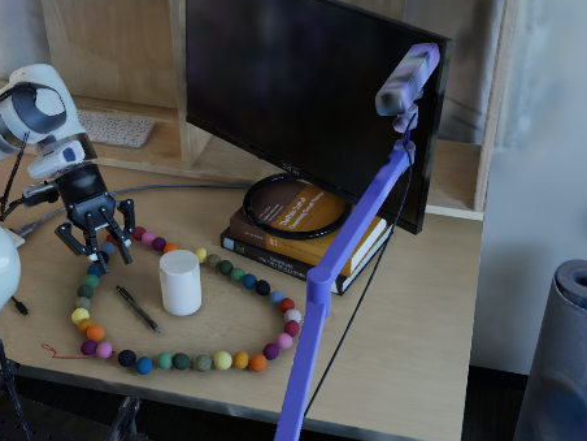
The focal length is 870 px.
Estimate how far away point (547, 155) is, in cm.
188.0
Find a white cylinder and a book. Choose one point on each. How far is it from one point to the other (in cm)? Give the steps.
White cylinder: pixel (178, 290), depth ≈ 141.4 cm
Book: pixel (277, 263), depth ≈ 153.7 cm
Difference across the image ≈ 16.1 cm
Depth difference = 153.7 - 141.4 = 12.3 cm
Straight-line distance = √(difference across the image² + depth difference²) = √(16.1² + 12.3²) = 20.3 cm
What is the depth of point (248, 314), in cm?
145.8
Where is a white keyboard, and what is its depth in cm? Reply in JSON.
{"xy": [104, 122], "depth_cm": 188.9}
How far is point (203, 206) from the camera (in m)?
1.698
